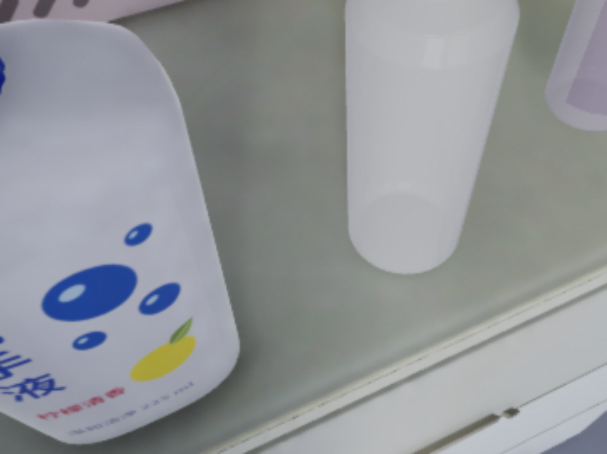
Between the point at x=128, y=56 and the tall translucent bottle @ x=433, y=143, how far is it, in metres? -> ~0.087 metres.
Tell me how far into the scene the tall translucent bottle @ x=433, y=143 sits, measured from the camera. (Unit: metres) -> ~0.176 metres.
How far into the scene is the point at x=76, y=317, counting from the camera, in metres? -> ~0.145 metres.
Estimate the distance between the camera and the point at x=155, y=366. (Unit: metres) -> ~0.182 metres.
